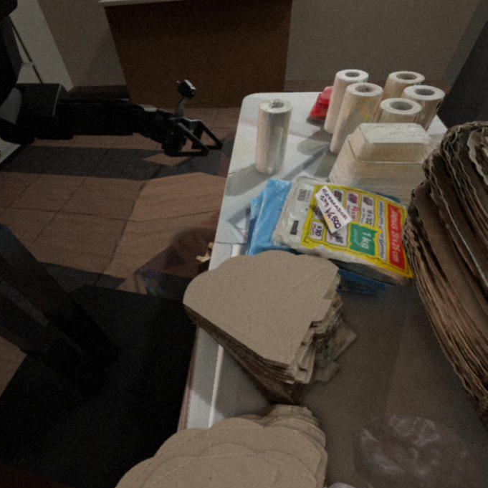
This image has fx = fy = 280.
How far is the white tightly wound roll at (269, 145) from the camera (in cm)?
79.2
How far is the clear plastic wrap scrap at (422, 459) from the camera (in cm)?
39.0
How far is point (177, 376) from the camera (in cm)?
94.6
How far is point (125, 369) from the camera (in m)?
0.975
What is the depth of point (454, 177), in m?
0.350
